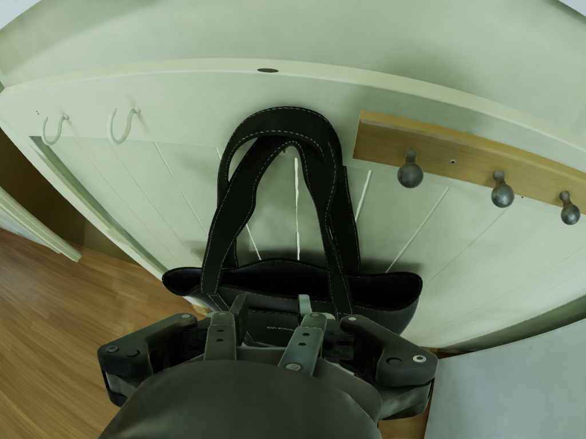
Operator: Which is at a greater distance from the camera, the spot at [405, 375] or the spot at [319, 322]? Answer in JSON.
Robot: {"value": "spot at [319, 322]"}
Operator: Now determine: the spot at [52, 303] or the black bag at [335, 209], which is farther from the camera? Answer in JSON.
Robot: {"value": "spot at [52, 303]"}
Operator: Which of the spot at [196, 50] or the spot at [77, 220] is the shorter distance from the camera? Answer in JSON.
Robot: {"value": "spot at [196, 50]"}
Operator: Find the depth of the spot at [202, 63]. Measure in centimeters. Answer in JSON.
Robot: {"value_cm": 20}
Operator: distance camera the spot at [2, 75]
Measure in centimeters. Answer in JSON.
Robot: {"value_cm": 24}
Operator: dist the black bag at [335, 209] to the spot at [405, 375]? Measure in centimeters. Answer in JSON.
Robot: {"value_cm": 22}
